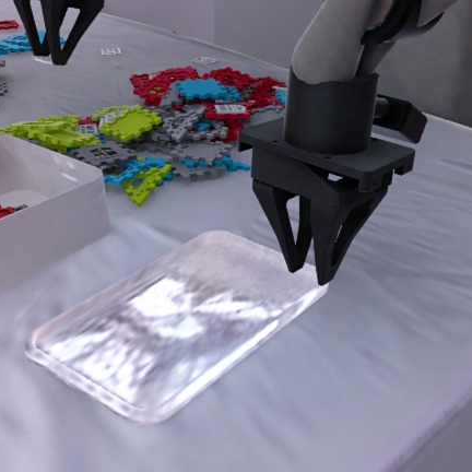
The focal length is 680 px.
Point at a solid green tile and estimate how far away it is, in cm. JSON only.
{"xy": [126, 125], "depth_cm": 73.7}
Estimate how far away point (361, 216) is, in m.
0.466
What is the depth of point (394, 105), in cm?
48.6
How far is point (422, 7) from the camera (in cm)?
36.6
